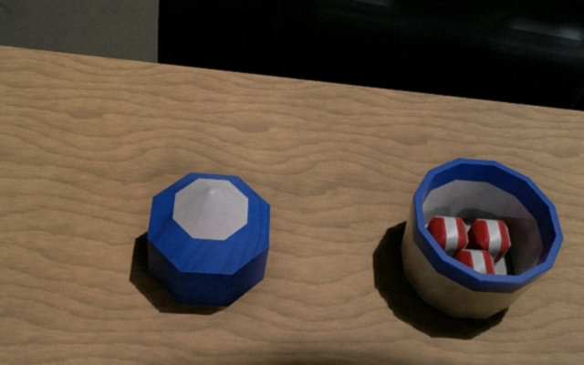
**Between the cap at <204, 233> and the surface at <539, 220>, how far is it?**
~112 mm

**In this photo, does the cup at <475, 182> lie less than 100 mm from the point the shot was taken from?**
no

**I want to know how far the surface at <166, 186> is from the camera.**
Looks like 266 mm.

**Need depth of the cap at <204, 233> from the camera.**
That's 222 mm.

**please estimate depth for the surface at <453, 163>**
The depth is 250 mm.

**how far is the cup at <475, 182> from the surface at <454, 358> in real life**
Roughly 61 mm in a straight line.

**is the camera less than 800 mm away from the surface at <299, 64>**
yes

